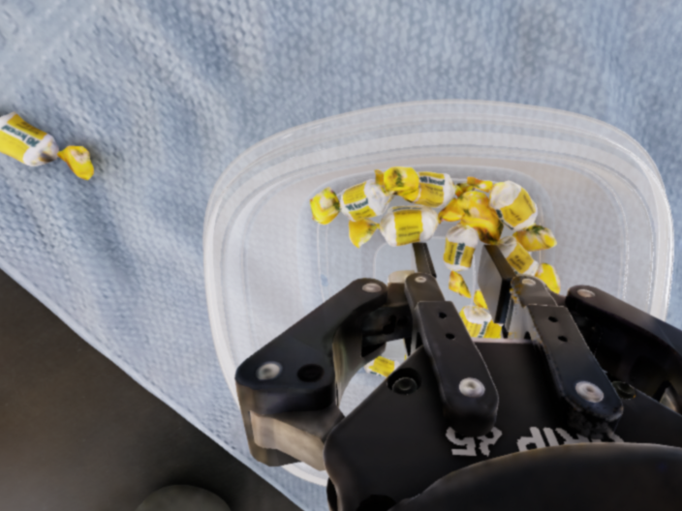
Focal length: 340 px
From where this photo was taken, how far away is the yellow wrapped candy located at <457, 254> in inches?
Roughly 6in.
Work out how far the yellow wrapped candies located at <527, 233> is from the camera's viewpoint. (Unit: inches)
Roughly 6in.
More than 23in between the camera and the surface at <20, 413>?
No.
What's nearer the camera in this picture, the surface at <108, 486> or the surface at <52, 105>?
The surface at <52, 105>.
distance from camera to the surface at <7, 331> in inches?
Roughly 10in.
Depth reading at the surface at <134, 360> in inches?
Roughly 9in.
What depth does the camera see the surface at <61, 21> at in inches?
Roughly 6in.
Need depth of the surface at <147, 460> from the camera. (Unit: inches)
Roughly 11in.
